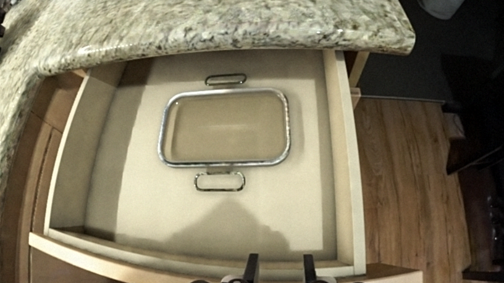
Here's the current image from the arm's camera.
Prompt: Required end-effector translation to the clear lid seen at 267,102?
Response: Looks like 2 centimeters left, 14 centimeters up and 19 centimeters forward.

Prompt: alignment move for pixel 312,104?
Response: Approximately 4 centimeters right and 14 centimeters up.

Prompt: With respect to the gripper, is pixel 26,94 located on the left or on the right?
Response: From what I can see, left.

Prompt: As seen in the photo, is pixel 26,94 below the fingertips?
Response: No.

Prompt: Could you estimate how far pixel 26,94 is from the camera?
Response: I'd estimate 23 centimeters.

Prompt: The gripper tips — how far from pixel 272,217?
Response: roughly 14 centimeters

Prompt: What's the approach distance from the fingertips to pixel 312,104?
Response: About 20 centimeters, forward only.

